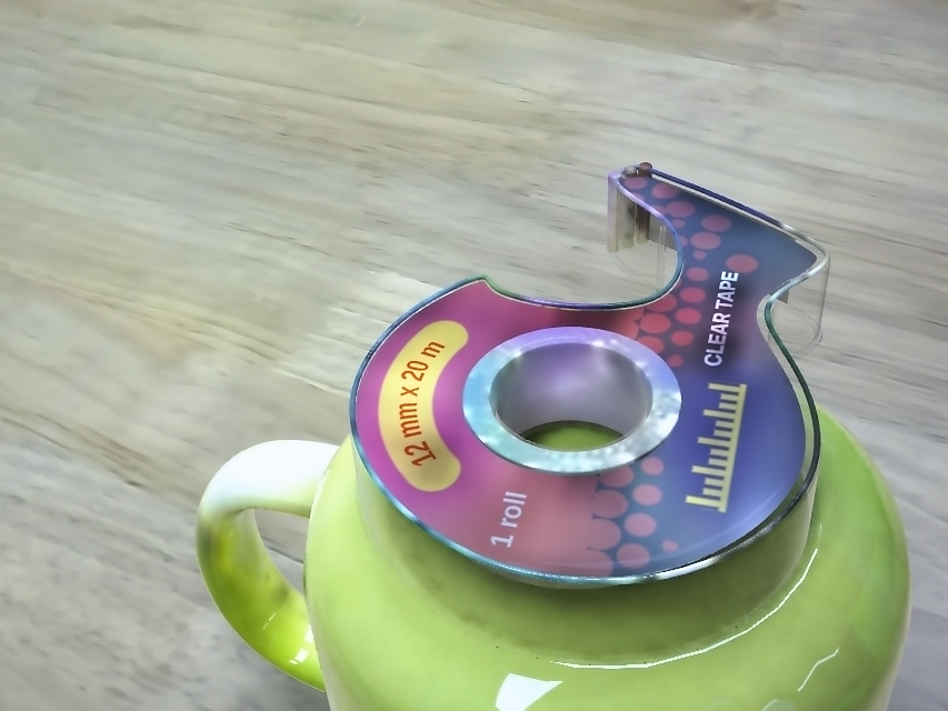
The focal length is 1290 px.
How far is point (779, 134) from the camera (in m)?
0.408
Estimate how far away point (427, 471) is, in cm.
16.9
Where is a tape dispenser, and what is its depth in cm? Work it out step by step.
Pixel: (732, 400)
Edge pixels: (349, 401), (819, 423)
Size in the image = √((819 - 349)² + (423 - 401)²) = 471 px
True size ≈ 6.2 cm
Depth = focal length × true size / size in the image = 1290 × 6.2 / 471 = 17.0 cm
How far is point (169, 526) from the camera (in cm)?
30.6
